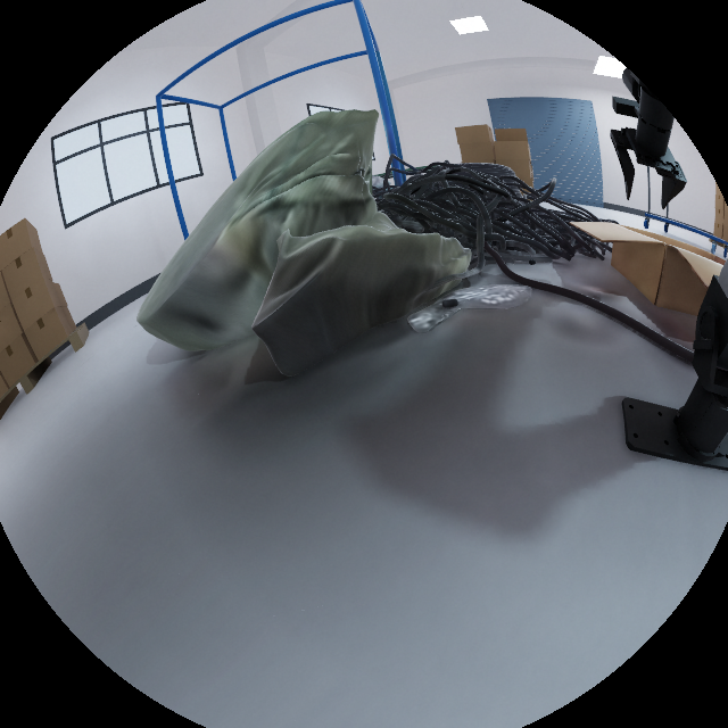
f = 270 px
Which is nearest the camera out of the open cardboard box located at (663, 288) and the blue metal rack located at (380, 90)? Tell me briefly.
Answer: That would be the open cardboard box.
From where this photo was taken, how far away is the long black rubber cord located at (607, 308)? Tell me briefly.
Answer: About 0.32 metres from the camera.
how far apart the clear plastic wrap located at (474, 296) and the blue metal rack located at (380, 90)
Tell me briefly.
Answer: I'd say 1.34 metres.
Give me the depth of the spot at (522, 199). Tell me briefly.
Answer: The spot at (522, 199) sits about 0.72 metres away.
i need the depth for the clear plastic wrap located at (474, 296)
Tell me briefly.
Answer: Roughly 0.45 metres.
